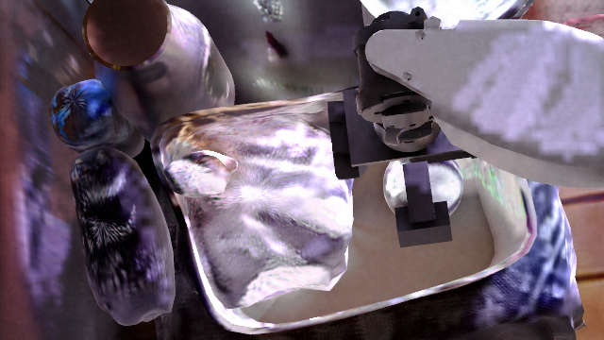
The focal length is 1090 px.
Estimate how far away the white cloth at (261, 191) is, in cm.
107.8
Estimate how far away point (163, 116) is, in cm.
103.8
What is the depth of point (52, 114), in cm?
102.7
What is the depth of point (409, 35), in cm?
73.5
